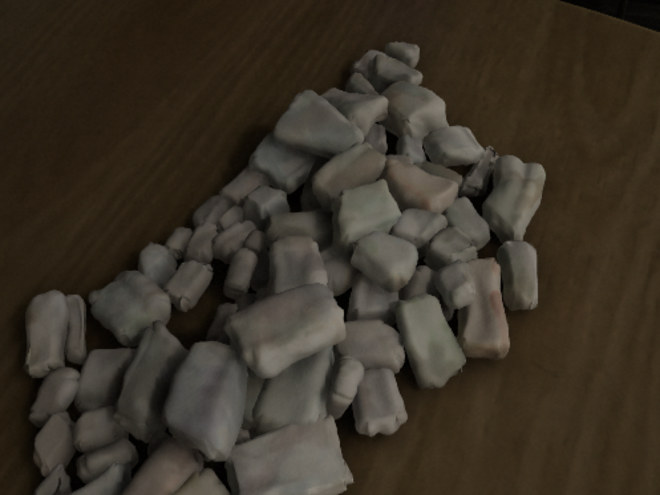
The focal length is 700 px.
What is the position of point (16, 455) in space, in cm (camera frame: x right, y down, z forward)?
(-9.1, 6.1, 20.5)

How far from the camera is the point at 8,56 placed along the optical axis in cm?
33.1

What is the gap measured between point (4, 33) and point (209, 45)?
10.5cm

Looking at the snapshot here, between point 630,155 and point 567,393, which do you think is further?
point 630,155

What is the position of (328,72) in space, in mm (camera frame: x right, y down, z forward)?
(-1, -76, 304)

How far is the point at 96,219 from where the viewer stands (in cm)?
26.1

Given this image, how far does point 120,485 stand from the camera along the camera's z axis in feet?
0.613

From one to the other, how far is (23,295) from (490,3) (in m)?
0.237

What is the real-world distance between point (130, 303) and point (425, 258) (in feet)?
0.316

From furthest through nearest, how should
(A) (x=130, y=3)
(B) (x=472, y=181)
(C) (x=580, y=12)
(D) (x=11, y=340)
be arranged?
(A) (x=130, y=3)
(C) (x=580, y=12)
(B) (x=472, y=181)
(D) (x=11, y=340)

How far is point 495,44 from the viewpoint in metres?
0.307

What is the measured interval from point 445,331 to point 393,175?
0.062 m

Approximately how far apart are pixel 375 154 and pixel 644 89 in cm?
11.9

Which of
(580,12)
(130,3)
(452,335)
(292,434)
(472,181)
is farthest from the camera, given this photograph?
(130,3)

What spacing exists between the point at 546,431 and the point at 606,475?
0.018 meters

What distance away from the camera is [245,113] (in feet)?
0.957

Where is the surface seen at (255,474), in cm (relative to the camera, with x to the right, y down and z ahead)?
(-1.9, 5.9, 18.4)

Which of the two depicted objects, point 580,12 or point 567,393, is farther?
point 580,12

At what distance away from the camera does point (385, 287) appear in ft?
0.716

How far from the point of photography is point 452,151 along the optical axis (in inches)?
9.97

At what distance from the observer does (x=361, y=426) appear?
195mm

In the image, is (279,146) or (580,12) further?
(580,12)

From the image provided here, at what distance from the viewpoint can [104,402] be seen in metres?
0.209
